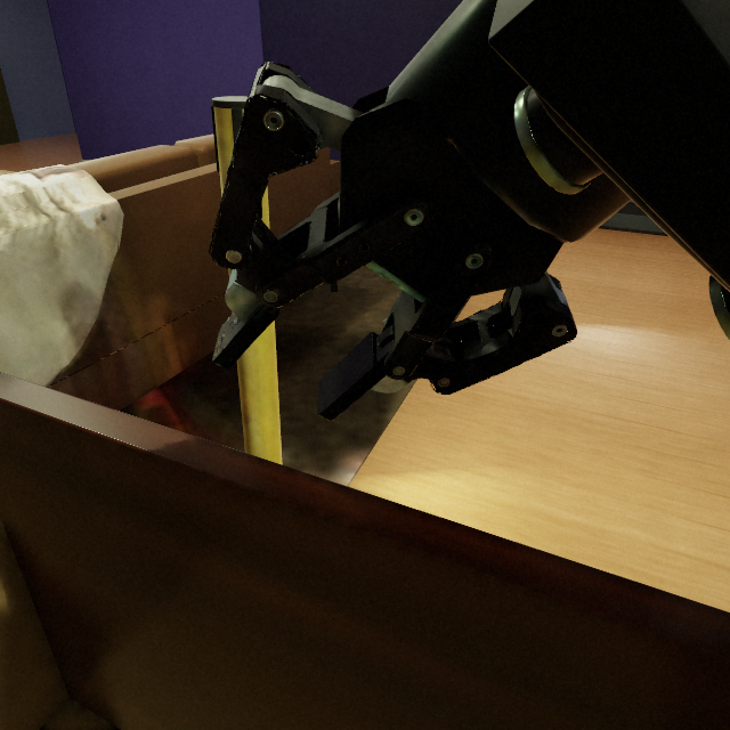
Q1. depth from camera for the spot at pixel (502, 411)
In centimeters, please.
A1. 202.1 cm

Q2. The spot at pixel (276, 486) nearer to the lens than the spot at pixel (80, 564)? True or false?
A2. True

Q3. Please report the distance between the lens and the spot at pixel (29, 186). In centimeters, please.
A3. 150.3 cm

Q4. Who's closer to the camera, the spot at pixel (341, 577) or the spot at pixel (86, 609)?
A4. The spot at pixel (341, 577)

Q5. Looking at this photo, what's the depth of the spot at pixel (431, 333) in centimeters?
A5. 21.3 cm

Q6. Length of the straight line joining the spot at pixel (502, 411) and the spot at pixel (276, 486) in centimeters?
A6. 189.8 cm

